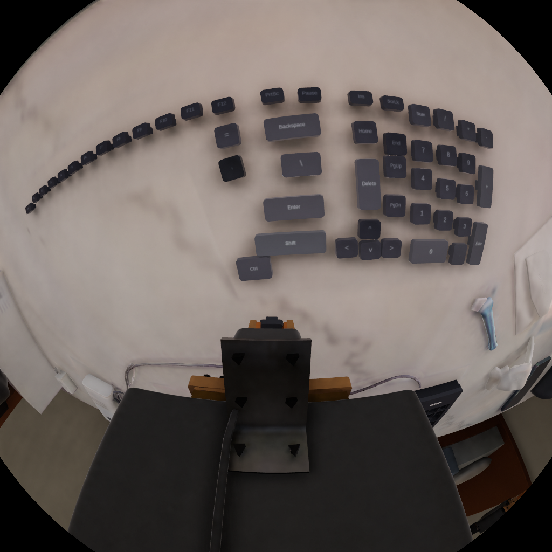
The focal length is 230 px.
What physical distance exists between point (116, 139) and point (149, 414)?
18.6 cm

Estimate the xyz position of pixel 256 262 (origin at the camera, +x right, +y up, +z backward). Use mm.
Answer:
(-14, 10, -162)

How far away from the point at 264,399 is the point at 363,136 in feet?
0.491

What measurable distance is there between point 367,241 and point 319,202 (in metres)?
0.044

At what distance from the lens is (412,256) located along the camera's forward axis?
0.489 feet

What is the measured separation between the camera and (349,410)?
7.5cm

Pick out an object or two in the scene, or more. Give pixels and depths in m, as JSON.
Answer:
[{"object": "enter keycap", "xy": [280, 205], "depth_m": 0.143}, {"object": "home keycap", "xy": [367, 132], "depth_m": 0.116}, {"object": "dark keycap", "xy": [232, 167], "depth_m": 0.134}]

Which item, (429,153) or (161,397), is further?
(429,153)

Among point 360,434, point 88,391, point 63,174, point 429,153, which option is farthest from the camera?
point 88,391

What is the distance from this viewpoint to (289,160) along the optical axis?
129mm

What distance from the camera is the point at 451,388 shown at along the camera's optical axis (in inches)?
8.62

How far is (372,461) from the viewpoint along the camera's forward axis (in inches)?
2.15

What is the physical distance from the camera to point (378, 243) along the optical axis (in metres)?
0.147

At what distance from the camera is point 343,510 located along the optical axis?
0.040 metres

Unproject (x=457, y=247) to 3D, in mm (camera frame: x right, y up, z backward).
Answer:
(146, 23, -141)

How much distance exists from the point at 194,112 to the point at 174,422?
0.171m

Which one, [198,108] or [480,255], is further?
[480,255]

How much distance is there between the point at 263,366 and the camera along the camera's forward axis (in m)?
0.065
